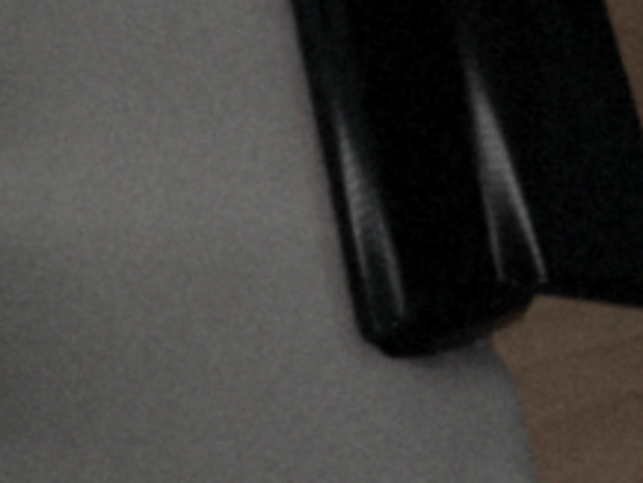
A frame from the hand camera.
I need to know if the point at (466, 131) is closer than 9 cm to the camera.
No

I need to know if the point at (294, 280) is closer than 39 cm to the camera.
Yes

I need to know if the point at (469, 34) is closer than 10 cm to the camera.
No

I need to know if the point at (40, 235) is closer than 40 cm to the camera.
Yes

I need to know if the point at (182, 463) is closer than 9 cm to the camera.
No

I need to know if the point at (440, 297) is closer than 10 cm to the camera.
No

